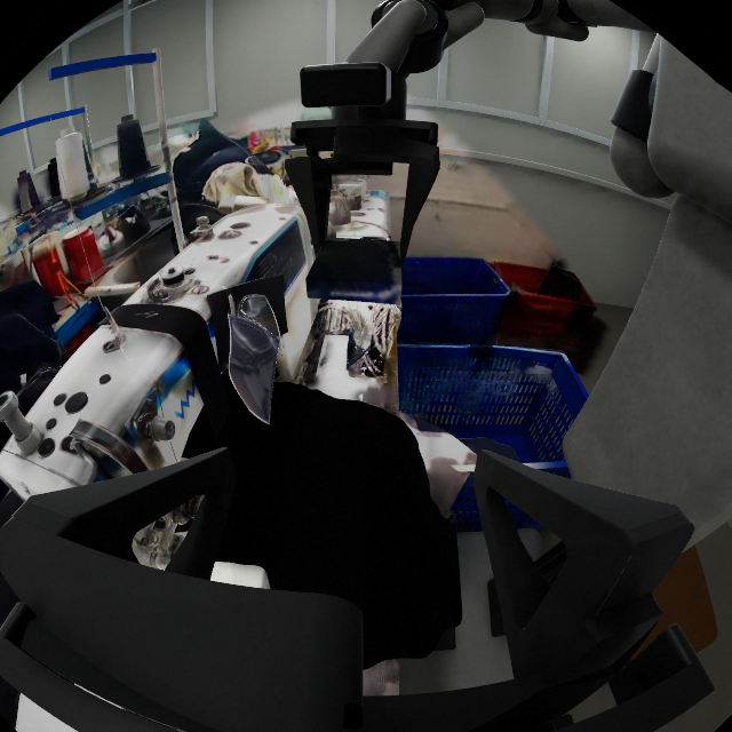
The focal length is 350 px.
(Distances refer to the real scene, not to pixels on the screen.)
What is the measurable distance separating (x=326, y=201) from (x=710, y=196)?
26.8 cm

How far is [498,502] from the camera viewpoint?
0.10m

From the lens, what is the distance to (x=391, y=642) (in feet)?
0.77

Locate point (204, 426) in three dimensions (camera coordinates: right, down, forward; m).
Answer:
(-0.193, 0.072, 0.381)

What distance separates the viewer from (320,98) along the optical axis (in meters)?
0.13

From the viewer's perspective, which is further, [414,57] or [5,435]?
[5,435]

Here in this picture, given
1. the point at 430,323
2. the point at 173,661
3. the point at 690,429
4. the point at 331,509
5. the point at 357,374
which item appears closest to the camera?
the point at 173,661

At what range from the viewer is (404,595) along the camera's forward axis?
27.0 centimetres

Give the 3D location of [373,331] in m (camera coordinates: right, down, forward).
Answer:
(0.012, -0.056, 0.560)

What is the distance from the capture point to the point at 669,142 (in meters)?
0.12

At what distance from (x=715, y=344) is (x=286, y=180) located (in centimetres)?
128.9

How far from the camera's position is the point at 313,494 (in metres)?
0.32

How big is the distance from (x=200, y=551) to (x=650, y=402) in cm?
27.6

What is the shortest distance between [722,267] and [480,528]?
1.03m

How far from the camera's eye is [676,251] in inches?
6.22

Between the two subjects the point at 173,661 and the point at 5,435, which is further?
the point at 5,435

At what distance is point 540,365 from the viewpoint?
1096 mm
